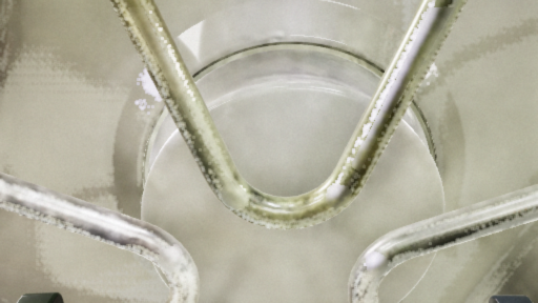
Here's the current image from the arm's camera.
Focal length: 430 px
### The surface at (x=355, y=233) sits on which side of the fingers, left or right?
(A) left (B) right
(B)

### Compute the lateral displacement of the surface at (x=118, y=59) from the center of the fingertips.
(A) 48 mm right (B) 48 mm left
(B)

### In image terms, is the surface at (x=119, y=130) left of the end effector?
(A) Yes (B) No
(A)

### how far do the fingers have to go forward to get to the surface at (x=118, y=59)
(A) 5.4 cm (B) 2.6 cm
(A)

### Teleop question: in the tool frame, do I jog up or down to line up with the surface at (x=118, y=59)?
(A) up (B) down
(A)

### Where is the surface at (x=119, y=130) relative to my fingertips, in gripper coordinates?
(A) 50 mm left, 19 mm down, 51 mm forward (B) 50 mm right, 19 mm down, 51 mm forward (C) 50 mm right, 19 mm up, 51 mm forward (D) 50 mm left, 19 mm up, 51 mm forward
(D)

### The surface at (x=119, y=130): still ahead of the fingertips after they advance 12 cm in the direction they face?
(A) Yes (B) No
(B)

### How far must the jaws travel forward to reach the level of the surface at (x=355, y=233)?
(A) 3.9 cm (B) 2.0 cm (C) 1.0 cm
(B)

